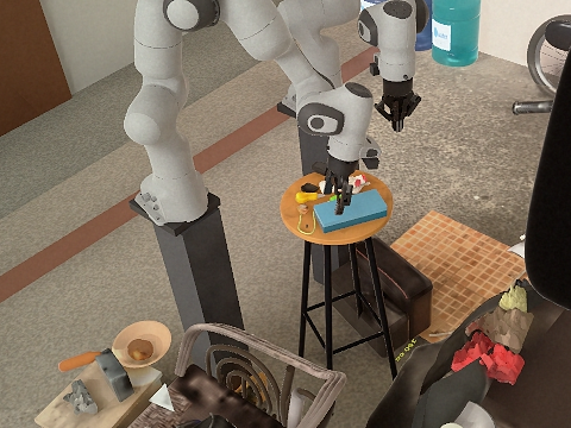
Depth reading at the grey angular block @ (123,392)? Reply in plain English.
I'd say 2.18 metres.

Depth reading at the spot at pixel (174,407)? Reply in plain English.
I'd say 1.99 metres.

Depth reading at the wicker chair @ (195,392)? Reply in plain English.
I'd say 2.03 metres.

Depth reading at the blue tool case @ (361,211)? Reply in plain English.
I'd say 1.86 metres.

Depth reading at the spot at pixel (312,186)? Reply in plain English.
I'd say 2.00 metres.

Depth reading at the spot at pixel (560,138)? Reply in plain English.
I'd say 1.47 metres.

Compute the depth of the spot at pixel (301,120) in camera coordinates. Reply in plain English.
Approximately 1.66 metres.

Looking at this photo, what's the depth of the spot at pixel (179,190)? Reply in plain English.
It's 1.87 metres away.

